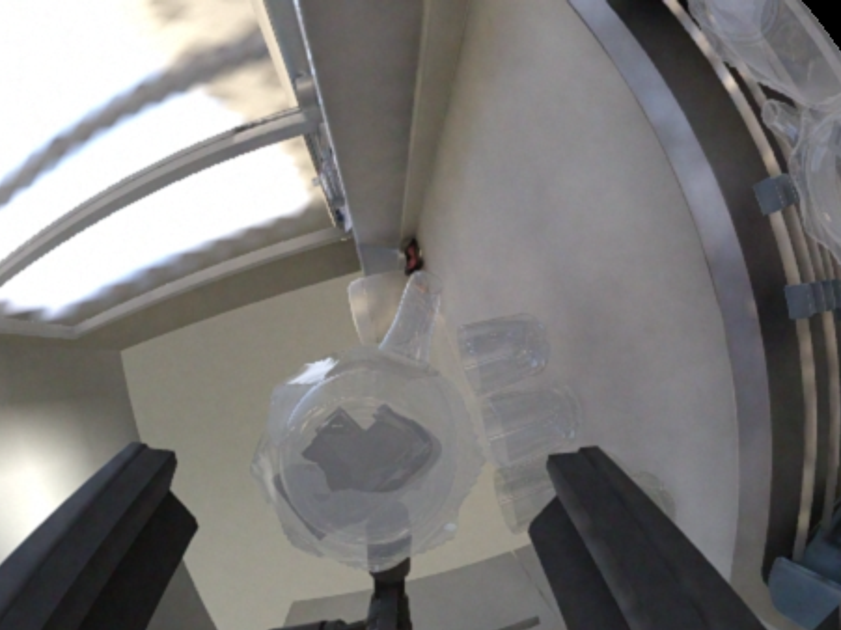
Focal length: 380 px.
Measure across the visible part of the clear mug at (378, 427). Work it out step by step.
Physical size ≈ 6.2 cm
Opposite edges: (320, 357), (458, 523)
Size in the image = sqrt((458 - 320)^2 + (523 - 357)^2) = 216 px
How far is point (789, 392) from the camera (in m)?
0.11
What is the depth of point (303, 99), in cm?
50.3
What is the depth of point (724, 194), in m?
0.11
